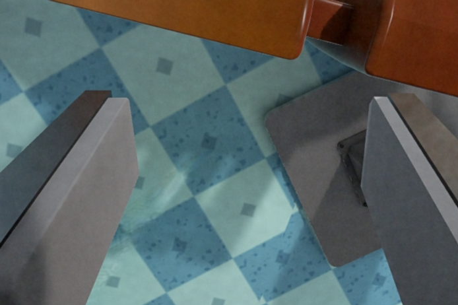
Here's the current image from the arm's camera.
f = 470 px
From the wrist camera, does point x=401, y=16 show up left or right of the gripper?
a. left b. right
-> b.
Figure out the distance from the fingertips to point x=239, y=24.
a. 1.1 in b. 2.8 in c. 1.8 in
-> b.
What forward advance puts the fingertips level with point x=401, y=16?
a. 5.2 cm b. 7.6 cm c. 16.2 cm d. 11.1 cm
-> b.
